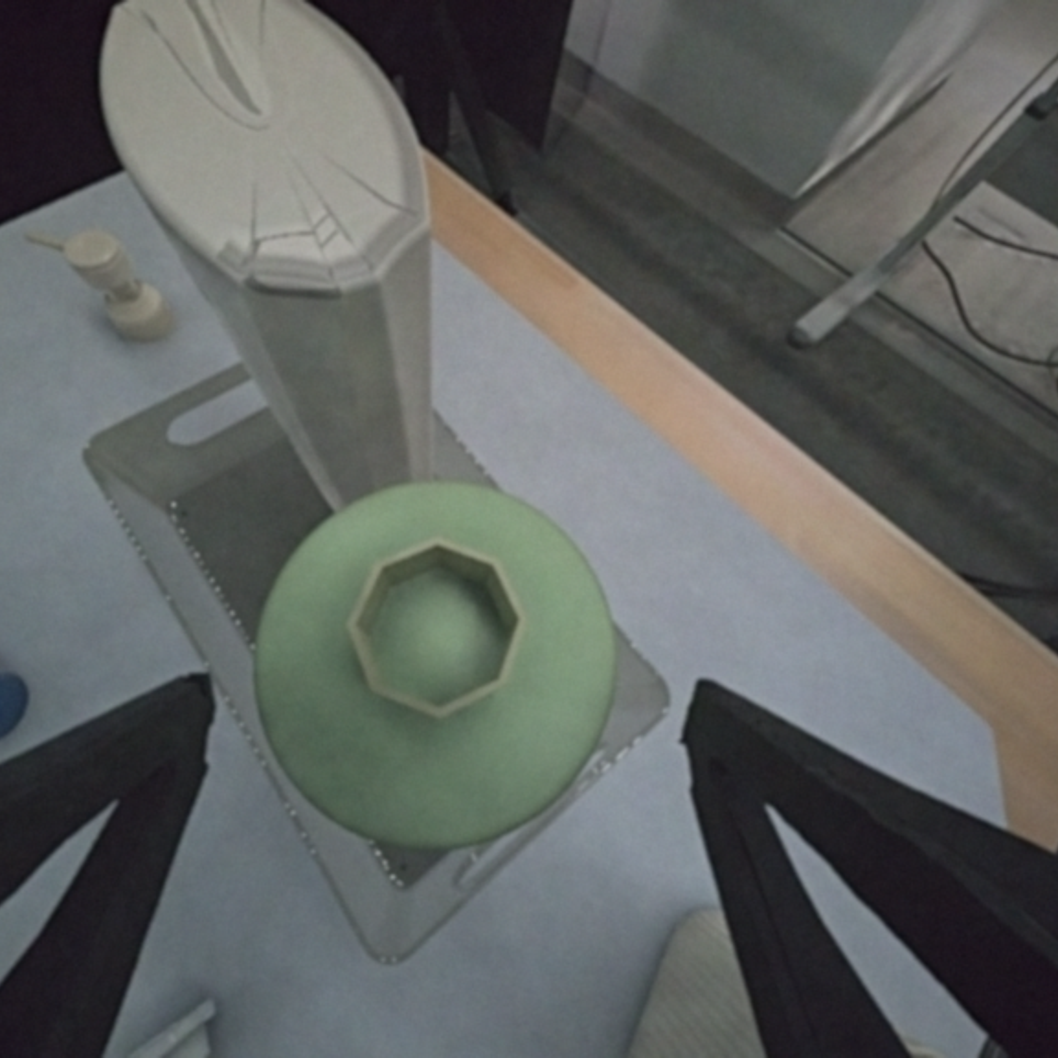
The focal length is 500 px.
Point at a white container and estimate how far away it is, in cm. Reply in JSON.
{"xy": [281, 153], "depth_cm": 9.9}
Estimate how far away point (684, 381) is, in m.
0.389
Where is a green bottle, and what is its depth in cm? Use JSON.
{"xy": [472, 719], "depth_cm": 9.5}
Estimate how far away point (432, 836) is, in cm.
9.3
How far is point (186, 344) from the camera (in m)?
0.344
